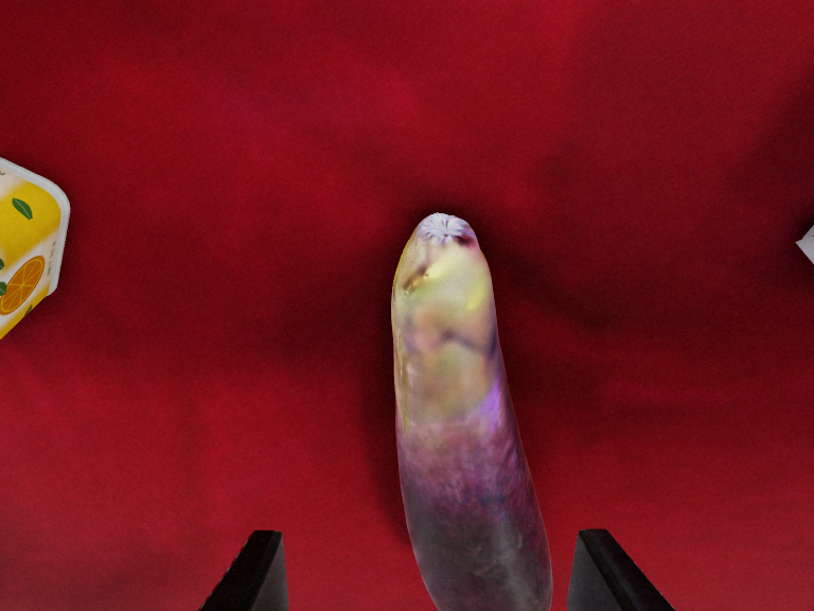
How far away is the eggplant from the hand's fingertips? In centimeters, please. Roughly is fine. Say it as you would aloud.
four centimetres

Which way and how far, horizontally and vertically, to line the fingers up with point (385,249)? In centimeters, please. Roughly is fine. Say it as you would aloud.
left by one centimetre, then up by five centimetres

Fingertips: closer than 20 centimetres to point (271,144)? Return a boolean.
true

